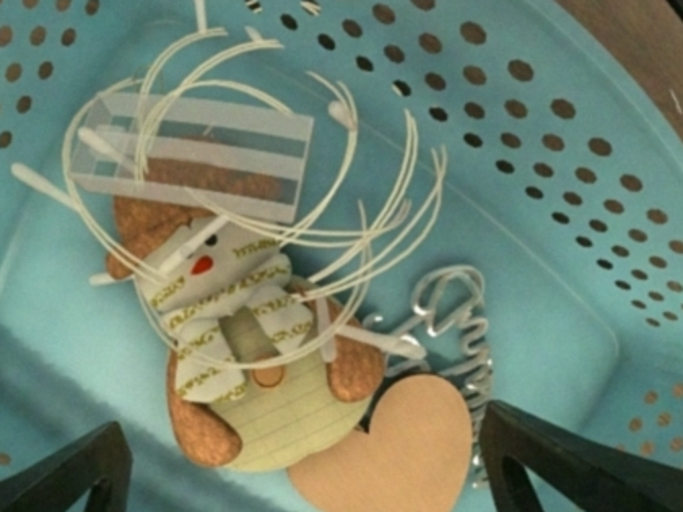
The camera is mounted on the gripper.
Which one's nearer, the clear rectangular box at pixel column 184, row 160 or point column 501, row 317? clear rectangular box at pixel column 184, row 160
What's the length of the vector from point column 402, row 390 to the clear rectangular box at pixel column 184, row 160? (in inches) 4.2
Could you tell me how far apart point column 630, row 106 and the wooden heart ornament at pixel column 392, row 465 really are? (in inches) 5.6
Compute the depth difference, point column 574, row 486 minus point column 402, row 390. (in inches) -3.3
